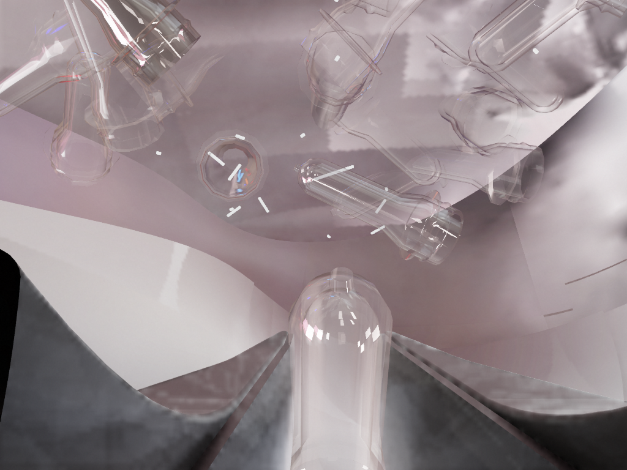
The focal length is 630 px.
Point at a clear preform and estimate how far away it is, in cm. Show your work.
Position in the image: (139, 40)
Edge pixels: (110, 45), (178, 12)
Apparent span = sqrt((178 - 110)^2 + (45 - 12)^2) = 76 px
Physical span ≈ 2.5 cm
Distance = focal length * physical span / apparent span = 630 * 2.5 / 76 = 20.7 cm
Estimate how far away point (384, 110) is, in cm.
27.1
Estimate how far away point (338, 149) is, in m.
0.294
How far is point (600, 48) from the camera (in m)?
0.236
